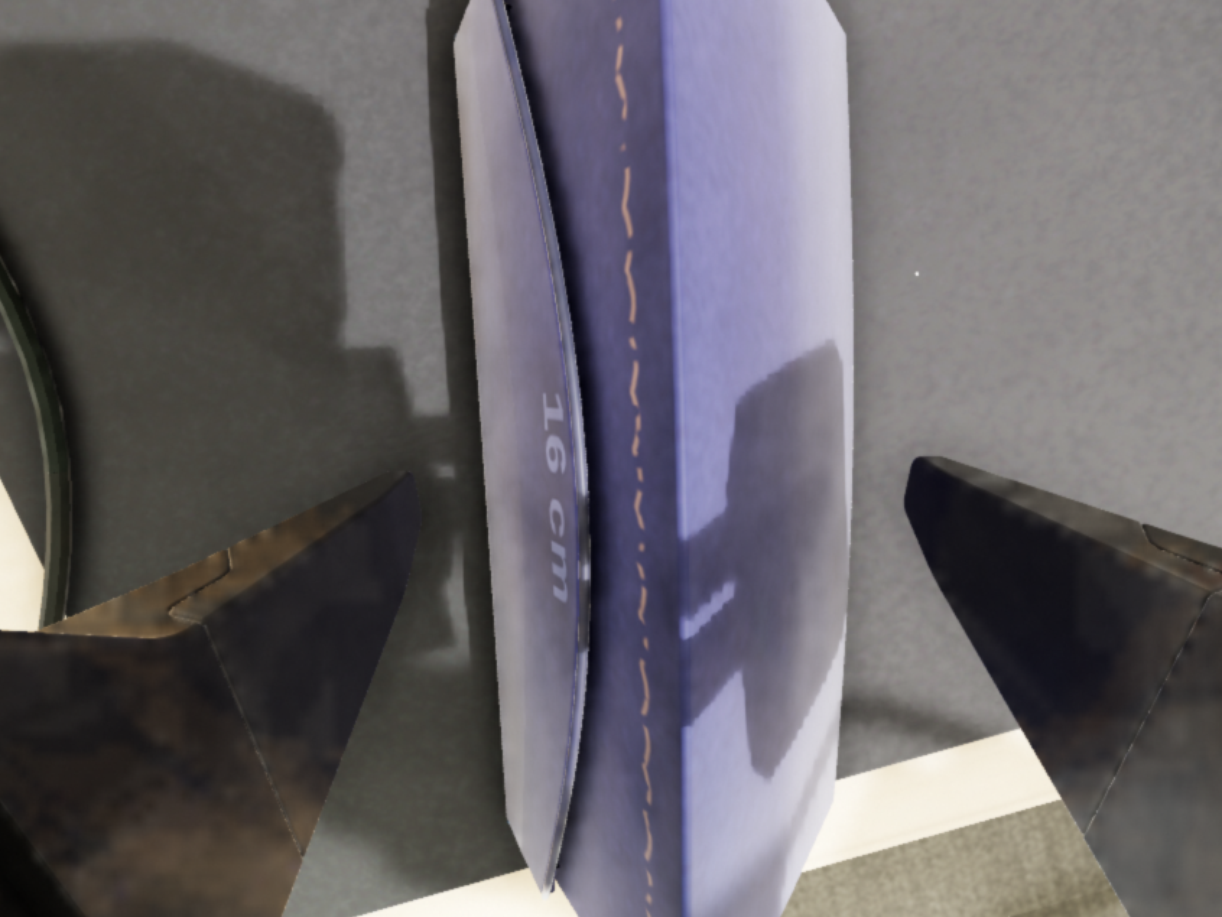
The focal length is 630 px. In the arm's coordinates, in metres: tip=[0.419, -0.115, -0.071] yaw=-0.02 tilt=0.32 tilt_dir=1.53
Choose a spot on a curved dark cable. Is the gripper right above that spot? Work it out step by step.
Curved dark cable: pixel (61, 539)
Where the gripper would land: (654, 473)
Error right in the picture ~ -0.122 m
Error up in the picture ~ -0.010 m
Picture right, in the arm's axes = (cos(yaw), sin(yaw)) = (cos(-0.02), sin(-0.02)) = (1.000, -0.020)
Picture up, in the arm's axes = (-sin(yaw), cos(yaw)) = (0.020, 1.000)
Move = error right * picture right + error up * picture up = -0.122 * (1.000, -0.020) + (-0.010) * (0.020, 1.000) = (-0.122, -0.008) m
Target = tip + move = (0.419, -0.115) + (-0.122, -0.008) = (0.297, -0.123) m
Distance to move = sqrt((-0.122)**2 + (-0.008)**2) = 0.122 m
Lined up (within 0.02 m)? 0.122 >= 0.02, so no
